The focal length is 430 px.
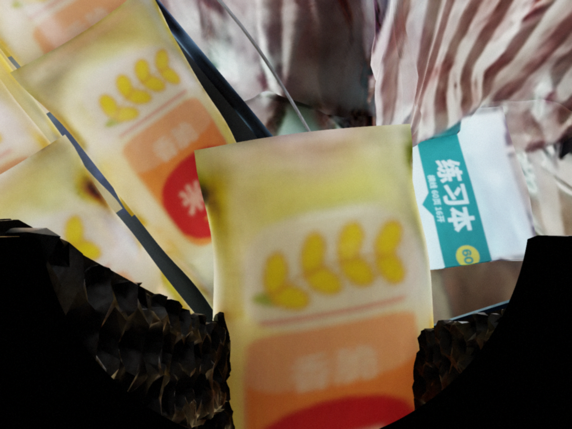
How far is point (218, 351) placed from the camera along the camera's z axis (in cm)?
6.5

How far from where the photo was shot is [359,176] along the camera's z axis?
78 mm

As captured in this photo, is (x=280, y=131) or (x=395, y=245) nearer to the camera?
(x=395, y=245)

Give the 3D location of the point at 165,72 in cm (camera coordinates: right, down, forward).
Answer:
(-3.4, -4.0, 12.4)

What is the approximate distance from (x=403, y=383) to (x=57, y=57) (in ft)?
0.396

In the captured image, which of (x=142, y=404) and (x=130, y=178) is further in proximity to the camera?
(x=130, y=178)

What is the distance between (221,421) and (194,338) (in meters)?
0.030

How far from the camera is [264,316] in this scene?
2.87 inches

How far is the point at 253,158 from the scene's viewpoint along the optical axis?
3.08 inches

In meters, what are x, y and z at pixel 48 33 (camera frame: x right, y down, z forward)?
(-0.068, -0.052, 0.124)

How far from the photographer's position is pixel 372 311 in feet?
0.245

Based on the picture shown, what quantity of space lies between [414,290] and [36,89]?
11.0 cm

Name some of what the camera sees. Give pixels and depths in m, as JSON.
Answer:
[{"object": "cord", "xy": [307, 128], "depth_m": 0.169}]

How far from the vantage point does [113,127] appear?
119mm

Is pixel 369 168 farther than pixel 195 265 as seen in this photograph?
No

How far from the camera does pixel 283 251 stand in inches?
2.83

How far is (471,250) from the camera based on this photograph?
655 mm
